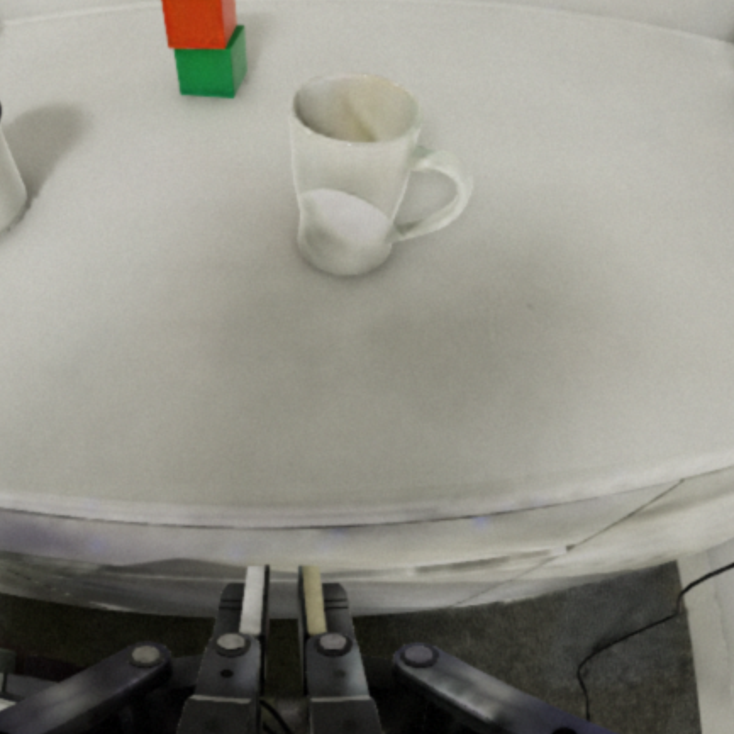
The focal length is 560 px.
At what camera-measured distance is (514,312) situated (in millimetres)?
337

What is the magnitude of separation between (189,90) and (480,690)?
472 mm

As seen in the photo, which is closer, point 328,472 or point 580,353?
point 328,472

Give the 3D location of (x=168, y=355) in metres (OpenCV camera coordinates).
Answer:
(-0.110, -0.005, 0.298)

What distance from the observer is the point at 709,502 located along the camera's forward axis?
472 mm

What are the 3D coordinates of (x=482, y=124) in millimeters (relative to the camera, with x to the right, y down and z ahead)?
(103, -200, 436)

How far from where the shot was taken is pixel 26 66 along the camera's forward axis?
17.44 inches

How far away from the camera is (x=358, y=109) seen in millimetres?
300

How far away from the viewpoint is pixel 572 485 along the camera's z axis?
0.284 m

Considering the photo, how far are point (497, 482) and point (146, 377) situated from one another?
194 mm

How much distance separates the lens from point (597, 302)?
347 mm

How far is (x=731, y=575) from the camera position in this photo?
967 millimetres

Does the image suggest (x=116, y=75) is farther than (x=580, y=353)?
Yes

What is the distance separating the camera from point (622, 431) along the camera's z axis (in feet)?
0.988

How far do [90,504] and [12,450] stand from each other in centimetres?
5.6

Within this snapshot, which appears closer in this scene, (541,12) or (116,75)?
(116,75)

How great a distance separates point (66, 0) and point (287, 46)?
0.306 meters
